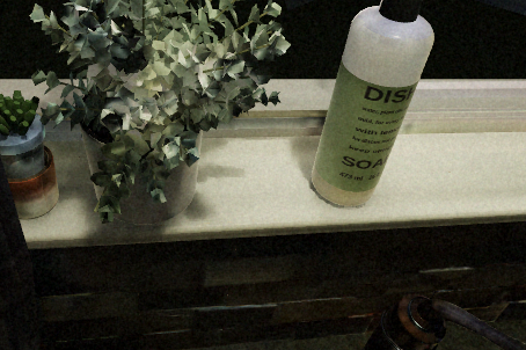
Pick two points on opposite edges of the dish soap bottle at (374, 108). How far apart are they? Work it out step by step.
Real span ≈ 6.0 cm
Edge pixels: (331, 96), (404, 117)
Span in pixels = √((404 - 331)² + (117 - 96)²) = 76 px
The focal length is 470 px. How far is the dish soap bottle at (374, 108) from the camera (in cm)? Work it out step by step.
Depth = focal length · real span / span in pixels = 470 · 6.0 / 76 = 37.1 cm
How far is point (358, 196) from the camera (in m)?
0.423
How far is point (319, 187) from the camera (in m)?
0.437
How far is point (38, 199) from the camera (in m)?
0.382
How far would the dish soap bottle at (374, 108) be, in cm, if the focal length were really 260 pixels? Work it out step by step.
Depth = focal length · real span / span in pixels = 260 · 6.0 / 76 = 20.5 cm
